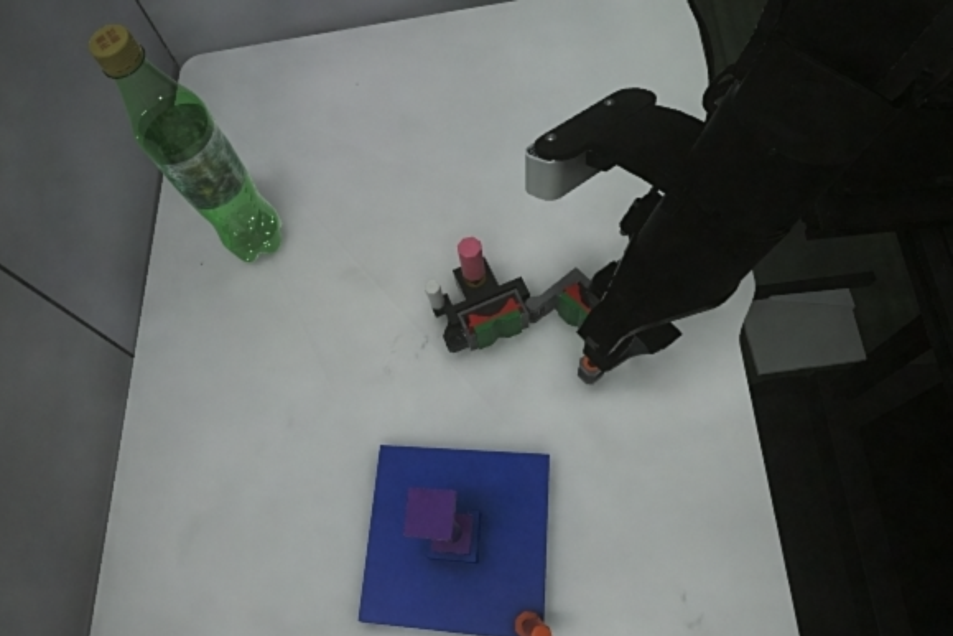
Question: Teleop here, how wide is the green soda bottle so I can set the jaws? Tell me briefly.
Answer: Measured across, the green soda bottle comes to 6.0 cm.

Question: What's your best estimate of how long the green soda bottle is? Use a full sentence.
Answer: The estimate for the length of the green soda bottle is 23.5 cm.

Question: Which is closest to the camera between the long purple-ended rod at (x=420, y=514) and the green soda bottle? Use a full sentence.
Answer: Looking at the long purple-ended rod at (x=420, y=514) and the green soda bottle, the camera sits closer to the long purple-ended rod.

